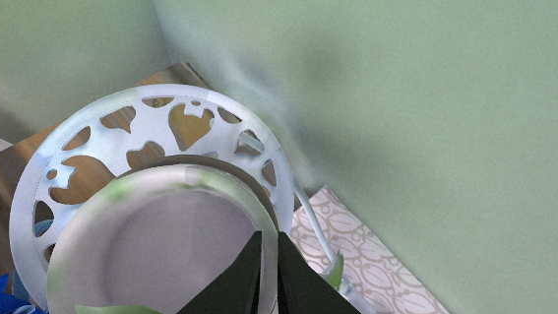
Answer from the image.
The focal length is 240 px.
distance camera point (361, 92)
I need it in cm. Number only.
21.5
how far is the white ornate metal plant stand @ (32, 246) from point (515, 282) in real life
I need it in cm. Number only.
39.6
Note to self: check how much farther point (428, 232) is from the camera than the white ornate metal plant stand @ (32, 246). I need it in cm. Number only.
9.7
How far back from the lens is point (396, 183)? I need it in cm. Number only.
25.3
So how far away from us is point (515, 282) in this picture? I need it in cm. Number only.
21.8
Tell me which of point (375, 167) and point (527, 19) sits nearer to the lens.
point (527, 19)
